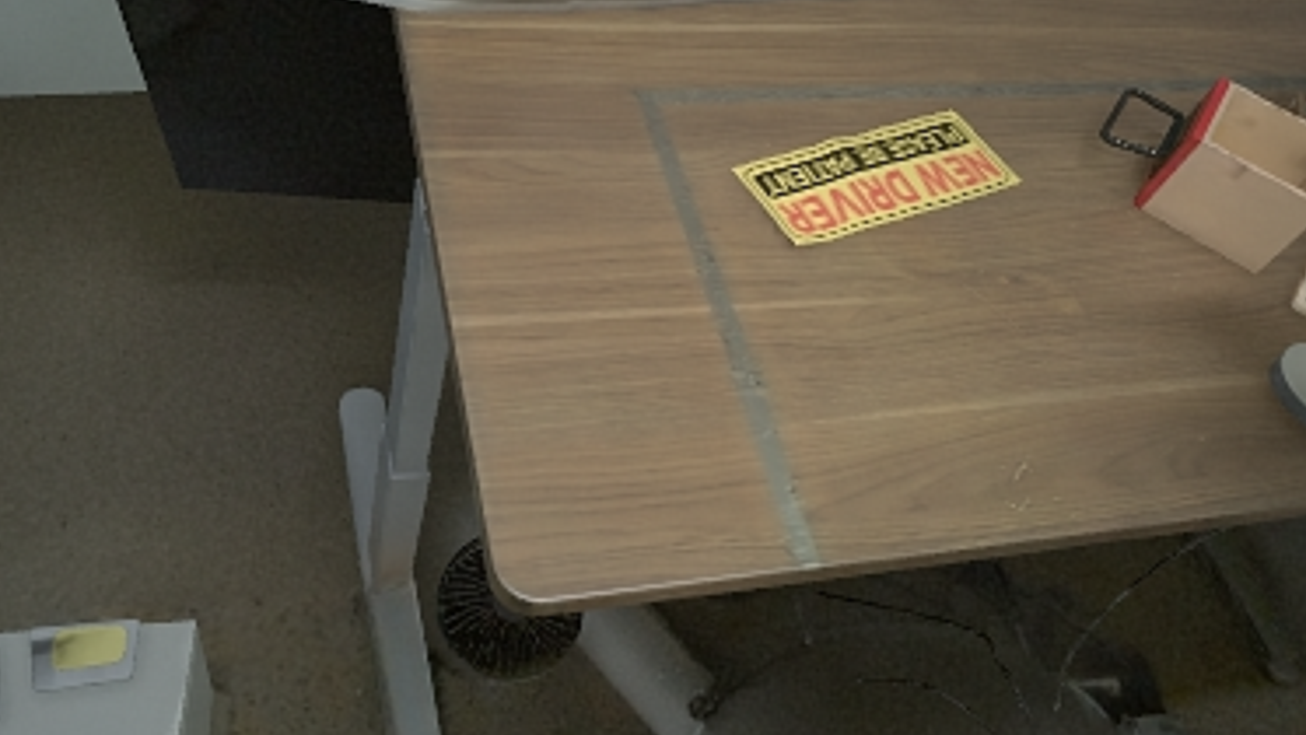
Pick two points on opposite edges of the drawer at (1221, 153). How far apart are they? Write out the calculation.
True span ≈ 14.5 cm
Endpoints: (1179, 230), (1255, 95)
Span in the image = √((1255 - 1179)² + (230 - 95)²) = 155 px
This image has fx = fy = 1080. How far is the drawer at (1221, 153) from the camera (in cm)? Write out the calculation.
Distance from the camera = focal length · true span / span in the image = 1080 · 14.5 / 155 = 101.0 cm
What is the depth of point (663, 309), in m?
0.844
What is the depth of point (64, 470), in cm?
159.8
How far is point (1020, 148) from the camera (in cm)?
104.0
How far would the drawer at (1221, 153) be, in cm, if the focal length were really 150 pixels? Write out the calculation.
Distance from the camera = focal length · true span / span in the image = 150 · 14.5 / 155 = 14.0 cm
